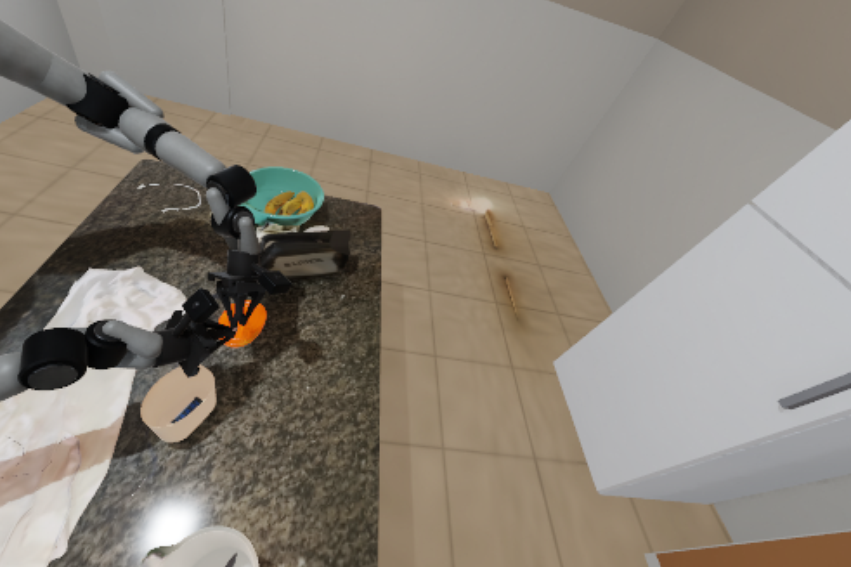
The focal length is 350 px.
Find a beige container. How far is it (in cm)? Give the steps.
Location: (172, 391)
Endpoints: (160, 379), (201, 421)
Apparent span = sqrt((201 - 160)^2 + (421 - 379)^2) = 59 px
Physical span ≈ 11.0 cm
Distance = focal length * physical span / apparent span = 350 * 11.0 / 59 = 65.3 cm
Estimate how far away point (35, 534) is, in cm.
52.3
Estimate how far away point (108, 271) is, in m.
0.85
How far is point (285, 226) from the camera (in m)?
1.05
